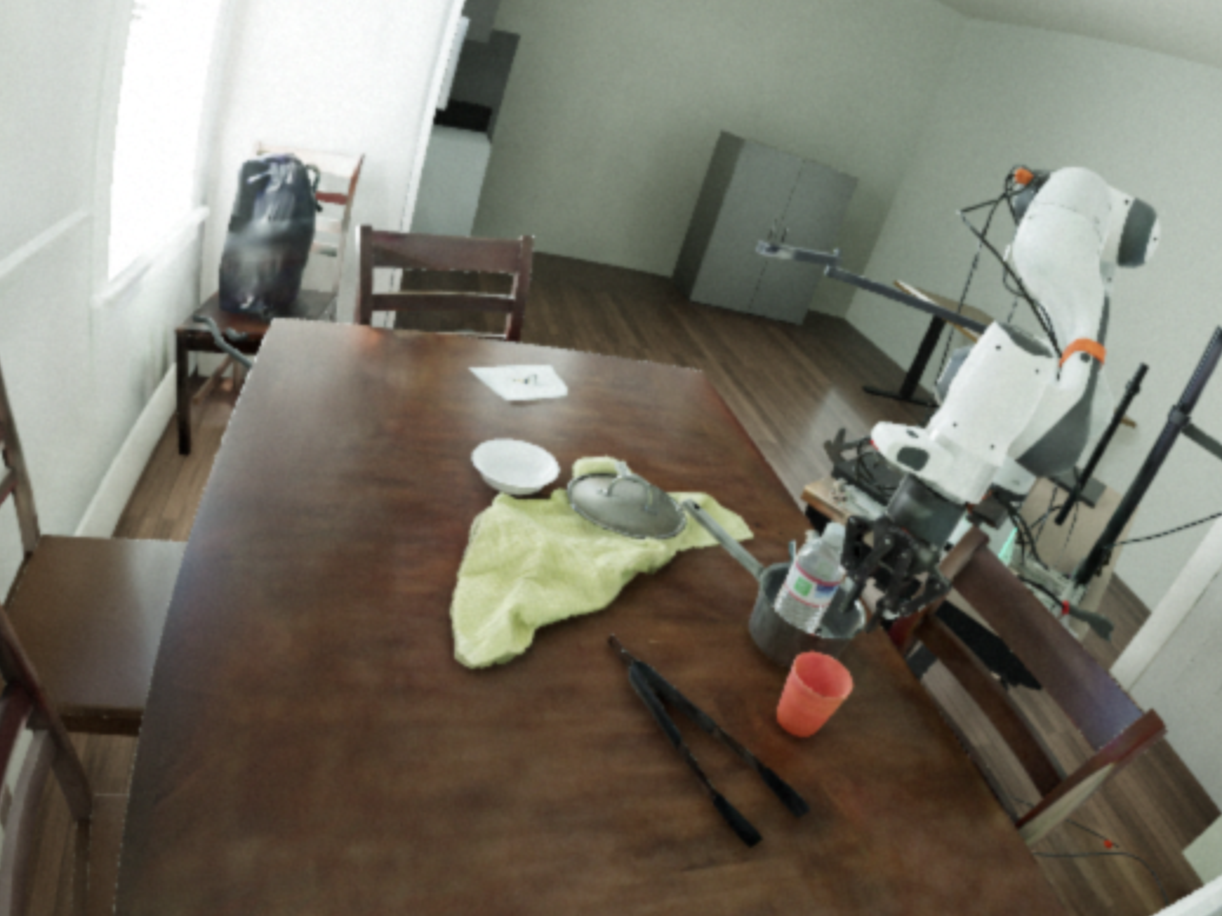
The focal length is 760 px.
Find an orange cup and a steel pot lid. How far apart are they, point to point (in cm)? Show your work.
Orange cup: pixel (794, 717), depth ~ 87.7 cm
Steel pot lid: pixel (589, 493), depth ~ 115.8 cm
Difference in the image plane ~ 40.1 cm
Depth difference = 115.8 - 87.7 = 28.1 cm
Total distance = sqrt(difference in the image plane**2 + depth difference**2) = sqrt(40.1**2 + 28.1**2) = 49.0 cm
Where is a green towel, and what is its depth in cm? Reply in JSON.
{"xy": [538, 580], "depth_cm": 95.3}
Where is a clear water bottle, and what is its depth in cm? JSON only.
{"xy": [804, 608], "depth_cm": 95.0}
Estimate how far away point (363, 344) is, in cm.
138.0
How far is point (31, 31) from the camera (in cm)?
71.4
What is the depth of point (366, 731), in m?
0.70
